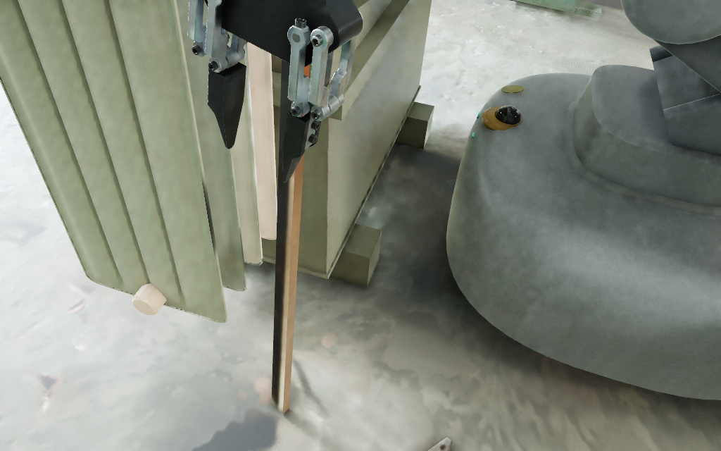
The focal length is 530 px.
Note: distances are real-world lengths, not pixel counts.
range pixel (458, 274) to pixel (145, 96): 21.5 inches
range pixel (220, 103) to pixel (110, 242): 13.9 inches
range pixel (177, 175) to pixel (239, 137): 4.2 inches
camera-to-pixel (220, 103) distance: 12.8 inches
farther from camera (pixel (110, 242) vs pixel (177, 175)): pixel (110, 242)
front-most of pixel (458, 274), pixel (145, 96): pixel (145, 96)
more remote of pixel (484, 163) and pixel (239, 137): pixel (484, 163)
